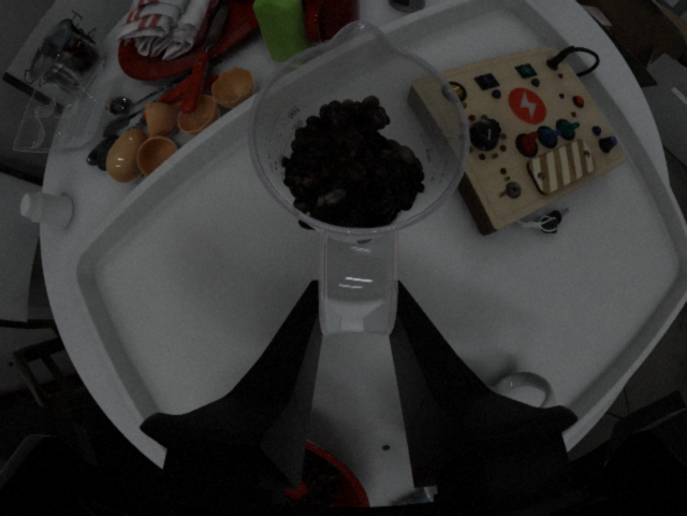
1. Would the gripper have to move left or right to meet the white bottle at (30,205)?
Left
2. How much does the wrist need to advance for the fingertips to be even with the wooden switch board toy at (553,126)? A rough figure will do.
17 cm
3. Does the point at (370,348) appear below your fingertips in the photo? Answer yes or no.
Yes
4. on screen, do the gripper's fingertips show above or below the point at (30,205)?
Below
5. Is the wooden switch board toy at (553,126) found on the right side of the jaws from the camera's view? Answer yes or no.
Yes
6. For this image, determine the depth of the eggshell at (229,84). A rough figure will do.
28 cm
